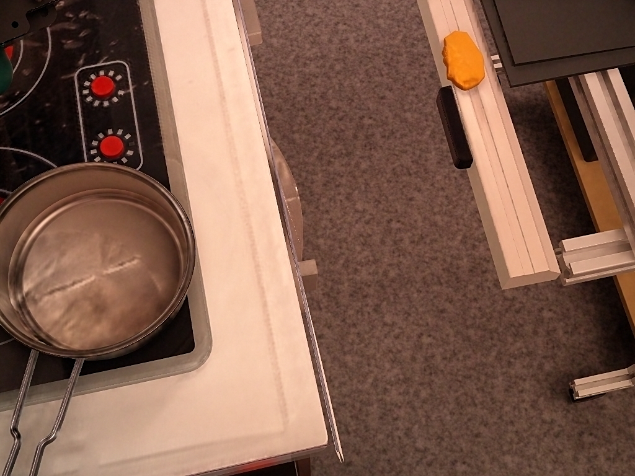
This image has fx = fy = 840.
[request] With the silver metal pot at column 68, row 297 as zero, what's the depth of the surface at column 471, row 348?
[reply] 65.1 cm
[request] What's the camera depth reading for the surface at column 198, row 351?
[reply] 39.8 cm
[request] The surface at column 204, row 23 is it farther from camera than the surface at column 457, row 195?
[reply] no
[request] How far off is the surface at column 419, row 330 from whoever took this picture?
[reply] 106.5 cm
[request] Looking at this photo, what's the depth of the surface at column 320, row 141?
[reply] 116.1 cm
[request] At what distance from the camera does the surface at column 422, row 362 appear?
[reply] 105.0 cm
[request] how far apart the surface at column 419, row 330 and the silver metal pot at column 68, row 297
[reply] 71.1 cm
